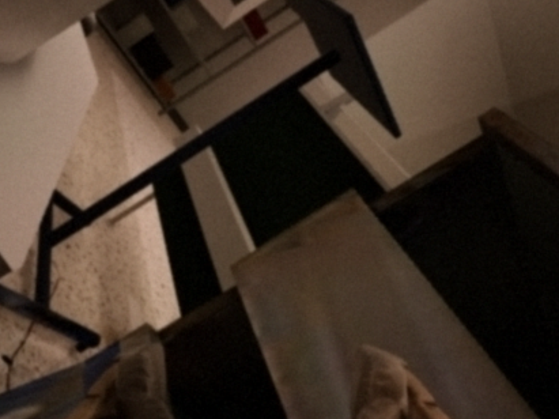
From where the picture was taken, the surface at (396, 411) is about 5.2 inches away.
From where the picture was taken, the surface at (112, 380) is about 5.7 inches away.
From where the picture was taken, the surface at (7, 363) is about 40.6 inches away.
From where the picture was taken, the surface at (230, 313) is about 20.3 inches away.
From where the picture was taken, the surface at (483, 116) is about 19.5 inches away.
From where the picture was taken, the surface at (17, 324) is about 44.6 inches away.
